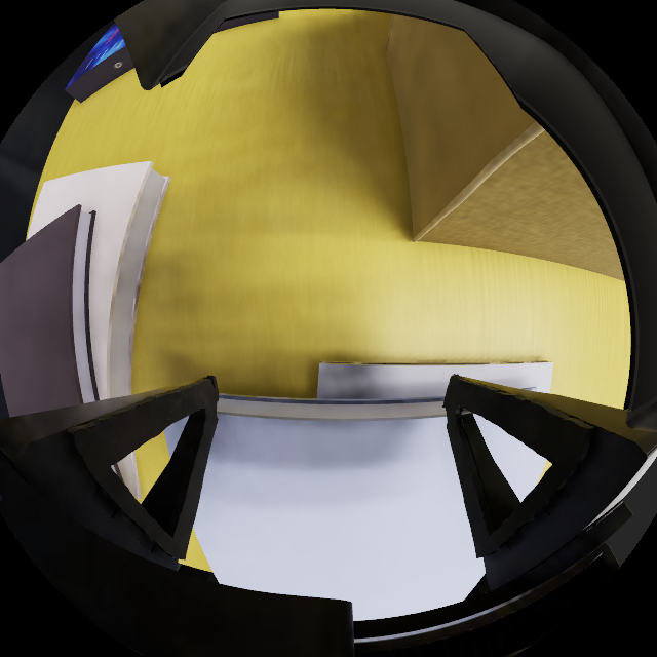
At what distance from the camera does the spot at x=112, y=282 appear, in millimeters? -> 114 mm.
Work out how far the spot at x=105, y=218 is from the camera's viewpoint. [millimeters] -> 112 mm.
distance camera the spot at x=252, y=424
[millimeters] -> 104 mm.
